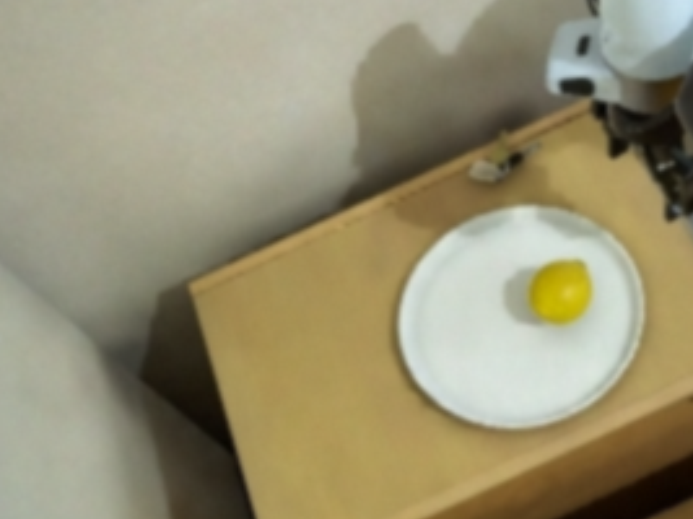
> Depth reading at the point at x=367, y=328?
Approx. 44.1 inches
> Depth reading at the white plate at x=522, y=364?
Approx. 40.6 inches
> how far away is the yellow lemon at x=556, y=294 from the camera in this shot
Approx. 39.1 inches
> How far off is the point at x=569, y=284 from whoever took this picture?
Approx. 39.1 inches
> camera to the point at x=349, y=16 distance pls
Approx. 43.6 inches
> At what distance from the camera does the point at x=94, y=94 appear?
Approx. 42.9 inches
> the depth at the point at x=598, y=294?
Approx. 41.1 inches
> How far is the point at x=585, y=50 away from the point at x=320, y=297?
Approx. 18.5 inches
